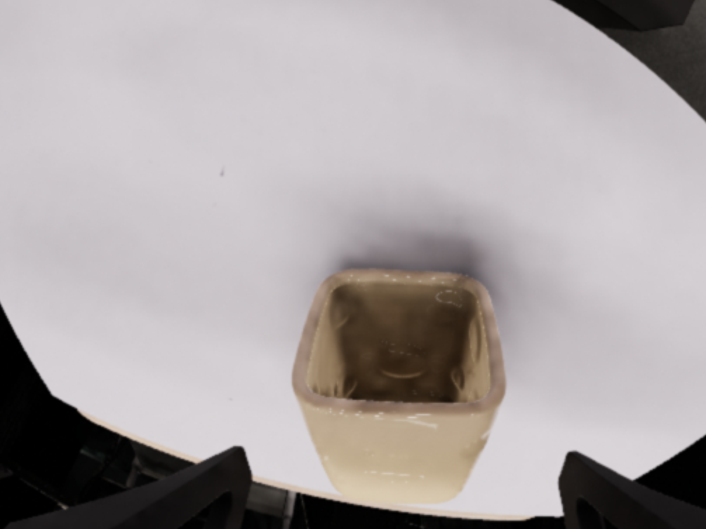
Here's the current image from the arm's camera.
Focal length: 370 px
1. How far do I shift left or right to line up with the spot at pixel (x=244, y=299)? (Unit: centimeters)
9.6cm to the left
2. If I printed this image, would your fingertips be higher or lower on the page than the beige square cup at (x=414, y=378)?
lower
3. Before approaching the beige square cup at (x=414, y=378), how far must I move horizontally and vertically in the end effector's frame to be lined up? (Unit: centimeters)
0.4cm to the right, 4.1cm down
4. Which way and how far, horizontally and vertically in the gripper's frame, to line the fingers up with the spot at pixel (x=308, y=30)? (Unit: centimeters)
3.8cm to the left, 14.3cm up
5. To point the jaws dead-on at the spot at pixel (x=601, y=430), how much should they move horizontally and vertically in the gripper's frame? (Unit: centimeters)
18.5cm to the right, 12.5cm down
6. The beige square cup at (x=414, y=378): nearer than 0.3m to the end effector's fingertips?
yes
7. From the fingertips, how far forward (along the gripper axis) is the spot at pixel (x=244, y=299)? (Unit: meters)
0.109m
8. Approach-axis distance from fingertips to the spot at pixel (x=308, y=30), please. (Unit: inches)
2.1in
